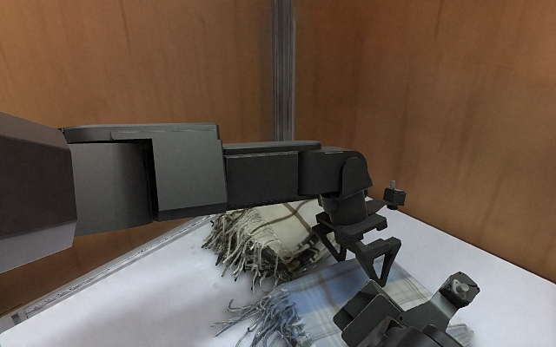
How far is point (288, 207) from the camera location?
727 millimetres

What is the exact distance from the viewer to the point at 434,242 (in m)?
0.712

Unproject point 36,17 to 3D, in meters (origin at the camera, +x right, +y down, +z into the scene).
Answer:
(-0.346, -0.224, 0.525)

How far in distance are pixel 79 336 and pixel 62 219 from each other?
43.2 centimetres

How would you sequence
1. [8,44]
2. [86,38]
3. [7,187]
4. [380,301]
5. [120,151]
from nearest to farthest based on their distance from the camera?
[7,187] < [120,151] < [380,301] < [8,44] < [86,38]

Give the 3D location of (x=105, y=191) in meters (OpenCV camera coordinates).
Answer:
(-0.164, 0.017, 0.348)

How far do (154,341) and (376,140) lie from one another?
0.559m

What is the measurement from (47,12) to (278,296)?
54.1 centimetres

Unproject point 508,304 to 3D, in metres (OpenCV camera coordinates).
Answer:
(0.368, 0.210, 0.583)

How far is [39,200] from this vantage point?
0.612 ft

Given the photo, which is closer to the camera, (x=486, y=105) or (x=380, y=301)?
(x=380, y=301)

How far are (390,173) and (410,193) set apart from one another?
59 mm

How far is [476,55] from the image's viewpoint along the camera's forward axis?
581 mm

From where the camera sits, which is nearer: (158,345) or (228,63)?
(158,345)

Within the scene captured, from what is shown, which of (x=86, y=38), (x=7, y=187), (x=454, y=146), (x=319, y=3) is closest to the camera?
(x=7, y=187)

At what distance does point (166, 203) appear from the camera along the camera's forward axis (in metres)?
0.379

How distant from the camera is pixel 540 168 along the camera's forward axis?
22.63 inches

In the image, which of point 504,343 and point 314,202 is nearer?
point 504,343

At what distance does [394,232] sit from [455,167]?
6.74 inches

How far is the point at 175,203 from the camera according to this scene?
0.384m

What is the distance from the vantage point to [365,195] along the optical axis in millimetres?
550

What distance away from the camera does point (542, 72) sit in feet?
1.732

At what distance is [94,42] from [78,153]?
0.337 m
